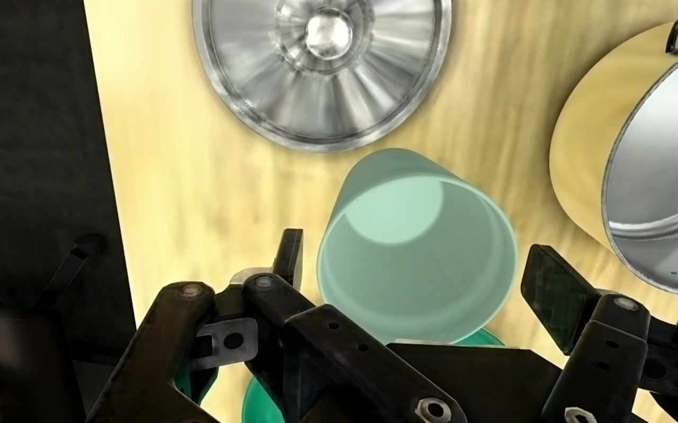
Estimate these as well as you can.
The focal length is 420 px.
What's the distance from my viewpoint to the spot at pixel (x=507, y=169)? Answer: 22.4 cm
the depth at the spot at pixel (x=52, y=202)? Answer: 102.6 cm
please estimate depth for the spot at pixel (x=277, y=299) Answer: 10.4 cm
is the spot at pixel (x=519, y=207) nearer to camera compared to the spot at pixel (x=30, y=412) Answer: Yep
